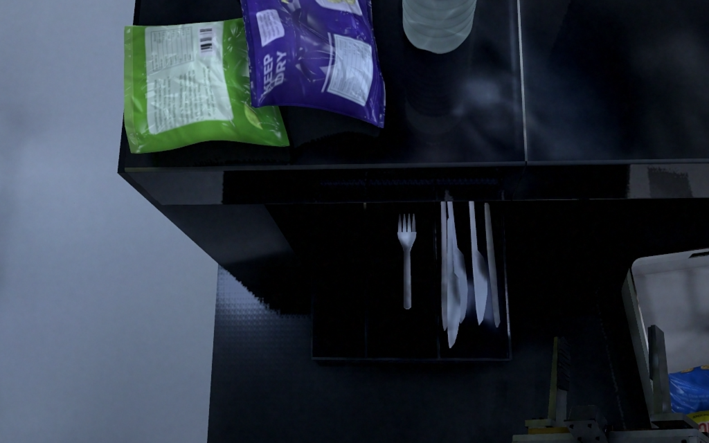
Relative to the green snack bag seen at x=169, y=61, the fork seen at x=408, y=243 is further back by 40.8 centimeters.
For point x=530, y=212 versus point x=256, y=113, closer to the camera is point x=256, y=113.
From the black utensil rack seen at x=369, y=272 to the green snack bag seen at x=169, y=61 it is 48.2 centimeters.
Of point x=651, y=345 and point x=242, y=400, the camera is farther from point x=242, y=400.
